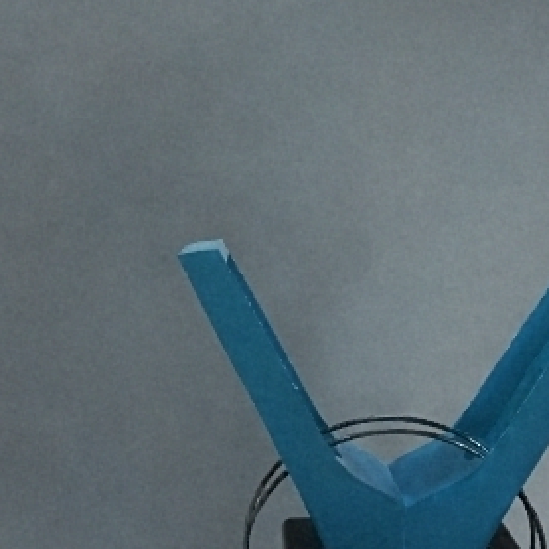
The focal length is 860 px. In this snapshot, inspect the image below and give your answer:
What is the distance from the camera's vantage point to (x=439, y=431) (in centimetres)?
23.8

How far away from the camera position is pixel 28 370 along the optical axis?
23.6 cm

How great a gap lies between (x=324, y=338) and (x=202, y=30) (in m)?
0.089

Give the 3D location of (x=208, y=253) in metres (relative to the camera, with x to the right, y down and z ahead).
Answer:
(-0.011, -0.003, 0.142)

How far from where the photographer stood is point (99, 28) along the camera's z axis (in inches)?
9.47

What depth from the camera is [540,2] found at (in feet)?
0.800

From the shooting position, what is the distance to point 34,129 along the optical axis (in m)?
0.239

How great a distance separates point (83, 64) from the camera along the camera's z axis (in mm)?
240

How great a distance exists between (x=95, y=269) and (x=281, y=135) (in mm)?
63

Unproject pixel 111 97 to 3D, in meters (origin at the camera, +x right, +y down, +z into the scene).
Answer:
(-0.044, -0.047, 0.240)

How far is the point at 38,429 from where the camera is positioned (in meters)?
0.236

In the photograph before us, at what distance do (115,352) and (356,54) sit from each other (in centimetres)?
10.5

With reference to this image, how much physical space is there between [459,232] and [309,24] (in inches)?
2.72

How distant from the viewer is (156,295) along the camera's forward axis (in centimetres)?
23.8
